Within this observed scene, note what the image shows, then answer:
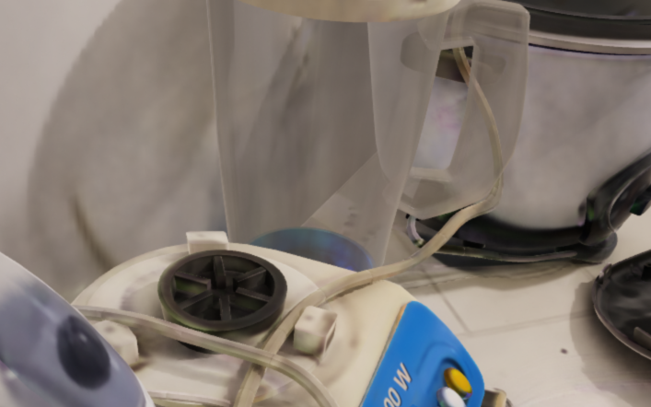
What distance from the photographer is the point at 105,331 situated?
1.034ft

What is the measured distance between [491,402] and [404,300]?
0.091 m

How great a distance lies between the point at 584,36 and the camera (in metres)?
0.462

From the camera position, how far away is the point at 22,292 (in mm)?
206

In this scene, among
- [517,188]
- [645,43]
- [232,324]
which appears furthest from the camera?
[517,188]

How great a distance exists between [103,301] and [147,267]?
0.031m

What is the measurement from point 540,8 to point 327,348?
26.0 cm

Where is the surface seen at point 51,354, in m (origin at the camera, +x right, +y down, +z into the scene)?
(-0.069, 0.038, 0.204)

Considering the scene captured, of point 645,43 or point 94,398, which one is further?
point 645,43

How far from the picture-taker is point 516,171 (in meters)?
0.526

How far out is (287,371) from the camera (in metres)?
0.300

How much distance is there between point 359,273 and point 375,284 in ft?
0.040

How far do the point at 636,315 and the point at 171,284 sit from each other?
1.102 feet

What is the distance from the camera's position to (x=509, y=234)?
1.863 feet

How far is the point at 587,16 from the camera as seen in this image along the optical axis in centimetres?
47.5

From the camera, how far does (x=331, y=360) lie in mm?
329

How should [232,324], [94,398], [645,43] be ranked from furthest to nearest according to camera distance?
[645,43], [232,324], [94,398]

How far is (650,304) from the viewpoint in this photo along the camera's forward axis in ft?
1.775

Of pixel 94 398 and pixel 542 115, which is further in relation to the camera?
pixel 542 115

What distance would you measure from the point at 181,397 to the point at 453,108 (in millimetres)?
289

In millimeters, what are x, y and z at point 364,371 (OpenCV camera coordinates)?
(16, 70, 328)

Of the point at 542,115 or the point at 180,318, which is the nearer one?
the point at 180,318

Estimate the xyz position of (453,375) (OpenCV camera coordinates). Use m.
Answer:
(0.058, 0.078, 0.359)
